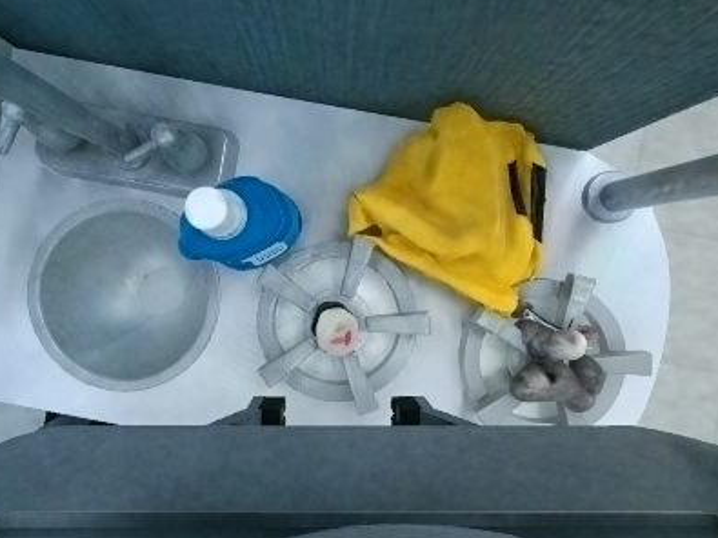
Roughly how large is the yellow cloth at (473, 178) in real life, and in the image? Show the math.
True size: about 12.4 cm
Edge pixels: (422, 274), (504, 121)
Apparent size = sqrt((504 - 422)^2 + (274 - 121)^2) = 174 px
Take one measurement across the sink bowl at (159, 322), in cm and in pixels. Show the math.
True size: about 16.0 cm
Edge pixels: (63, 220), (181, 373)
Apparent size = sqrt((181 - 63)^2 + (373 - 220)^2) = 193 px
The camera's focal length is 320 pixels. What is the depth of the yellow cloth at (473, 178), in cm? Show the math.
Distance from the camera = focal length * true size / apparent size = 320 * 12.4 / 174 = 22.8 cm
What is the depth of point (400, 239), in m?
0.235
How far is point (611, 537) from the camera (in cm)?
6.0
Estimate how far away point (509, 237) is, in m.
0.245
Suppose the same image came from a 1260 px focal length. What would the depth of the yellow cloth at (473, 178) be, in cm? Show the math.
Distance from the camera = focal length * true size / apparent size = 1260 * 12.4 / 174 = 89.8 cm
